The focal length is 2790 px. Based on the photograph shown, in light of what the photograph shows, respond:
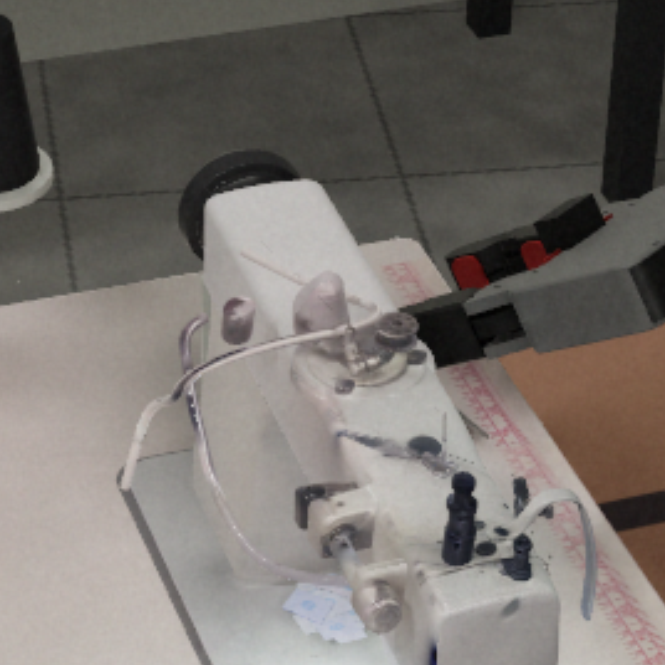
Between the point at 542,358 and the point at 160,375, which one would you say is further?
the point at 542,358

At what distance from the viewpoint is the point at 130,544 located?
1.84 metres

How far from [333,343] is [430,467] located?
0.413 feet

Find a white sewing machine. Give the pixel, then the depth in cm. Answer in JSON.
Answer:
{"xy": [457, 616], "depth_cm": 146.0}

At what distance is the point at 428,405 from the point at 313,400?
0.07m

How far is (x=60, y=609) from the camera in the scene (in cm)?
178.5

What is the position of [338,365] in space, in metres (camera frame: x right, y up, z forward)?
(0.004, -0.020, 1.624)

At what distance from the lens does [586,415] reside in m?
2.73

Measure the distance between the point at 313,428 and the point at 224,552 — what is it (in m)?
0.24

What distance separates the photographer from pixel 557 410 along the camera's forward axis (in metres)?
2.74

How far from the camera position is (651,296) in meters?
1.70

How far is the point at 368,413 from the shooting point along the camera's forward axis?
1590 millimetres

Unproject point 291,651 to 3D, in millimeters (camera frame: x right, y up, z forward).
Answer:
(-26, -200, 1754)

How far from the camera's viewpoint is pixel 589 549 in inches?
60.06

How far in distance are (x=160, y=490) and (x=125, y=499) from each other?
2.5cm

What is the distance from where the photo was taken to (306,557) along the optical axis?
1.80 meters

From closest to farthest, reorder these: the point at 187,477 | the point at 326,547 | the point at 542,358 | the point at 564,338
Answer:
the point at 326,547 < the point at 564,338 < the point at 187,477 < the point at 542,358

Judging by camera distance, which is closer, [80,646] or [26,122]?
[80,646]
